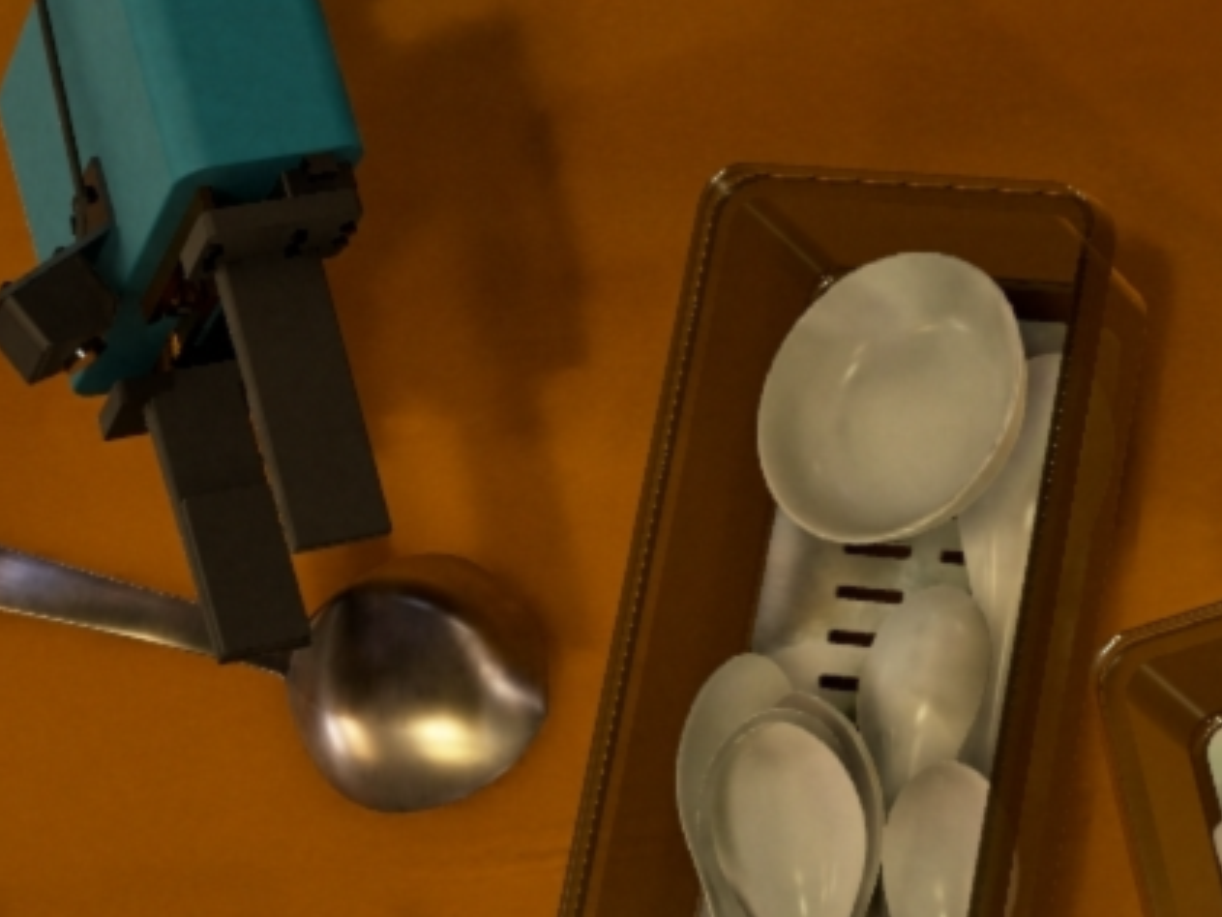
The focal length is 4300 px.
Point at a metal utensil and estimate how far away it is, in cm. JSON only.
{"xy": [468, 697], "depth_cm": 112.3}
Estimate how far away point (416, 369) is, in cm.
118.3
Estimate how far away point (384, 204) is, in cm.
120.5
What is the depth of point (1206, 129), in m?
1.129
